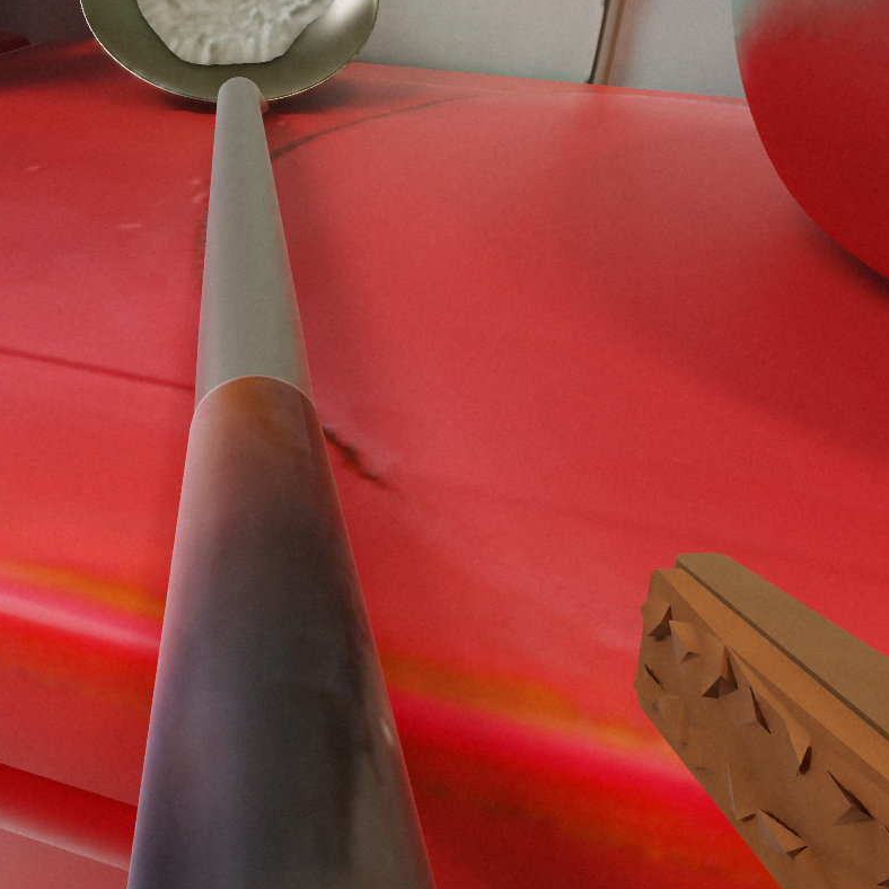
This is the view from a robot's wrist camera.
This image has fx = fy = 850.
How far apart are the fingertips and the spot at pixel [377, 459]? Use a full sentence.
The gap between the jaw tips and the spot at pixel [377, 459] is about 11.0 centimeters.

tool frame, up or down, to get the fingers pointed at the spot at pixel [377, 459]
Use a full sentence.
In the gripper frame, pointing straight at the spot at pixel [377, 459] requires the gripper to move down.

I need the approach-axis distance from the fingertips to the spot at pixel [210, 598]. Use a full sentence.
The forward offset of the spot at pixel [210, 598] from the gripper's fingertips along the gripper's axis is 3.3 centimeters.

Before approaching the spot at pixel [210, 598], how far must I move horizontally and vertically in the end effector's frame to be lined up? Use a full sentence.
To center the spot at pixel [210, 598] on the tool axis, the gripper moves 0.8 centimeters to the left and 1.1 centimeters down.

